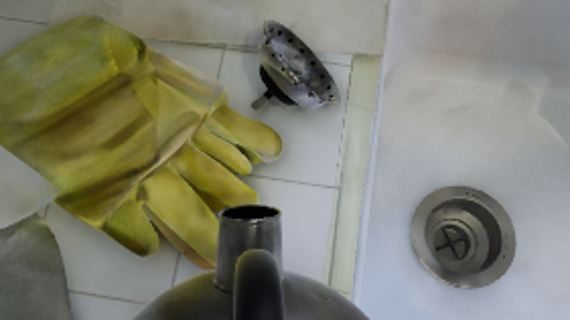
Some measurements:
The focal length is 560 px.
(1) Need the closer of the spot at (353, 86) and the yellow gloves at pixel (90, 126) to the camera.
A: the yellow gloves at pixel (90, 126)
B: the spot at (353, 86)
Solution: A
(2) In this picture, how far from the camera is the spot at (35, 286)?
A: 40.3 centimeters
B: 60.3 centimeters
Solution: A
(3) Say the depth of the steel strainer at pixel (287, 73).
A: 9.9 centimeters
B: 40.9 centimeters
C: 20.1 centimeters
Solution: B
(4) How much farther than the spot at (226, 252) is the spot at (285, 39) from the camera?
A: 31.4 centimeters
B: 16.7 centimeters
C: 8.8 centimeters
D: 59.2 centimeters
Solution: B
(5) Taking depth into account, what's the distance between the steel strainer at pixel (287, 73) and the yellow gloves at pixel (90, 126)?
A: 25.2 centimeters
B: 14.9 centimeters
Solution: B
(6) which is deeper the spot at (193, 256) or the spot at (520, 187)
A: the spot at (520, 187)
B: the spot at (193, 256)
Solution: A
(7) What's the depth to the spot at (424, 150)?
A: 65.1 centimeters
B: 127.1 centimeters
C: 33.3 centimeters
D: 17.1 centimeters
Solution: A
